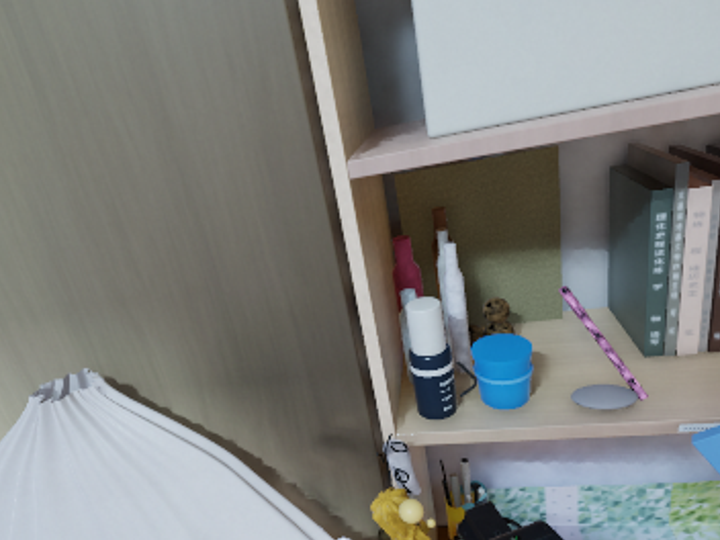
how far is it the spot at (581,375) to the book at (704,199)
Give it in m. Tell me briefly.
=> 0.248 meters
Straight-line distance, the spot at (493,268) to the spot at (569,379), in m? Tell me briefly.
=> Approximately 0.214 meters.
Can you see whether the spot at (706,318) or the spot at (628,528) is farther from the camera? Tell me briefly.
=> I think the spot at (628,528).
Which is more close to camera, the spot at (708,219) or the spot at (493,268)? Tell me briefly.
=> the spot at (708,219)
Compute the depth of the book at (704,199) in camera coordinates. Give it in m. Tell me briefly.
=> Approximately 0.637 meters.
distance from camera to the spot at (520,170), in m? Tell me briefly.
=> Its depth is about 0.785 meters.
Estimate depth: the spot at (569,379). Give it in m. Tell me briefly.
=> The depth is 0.694 meters.
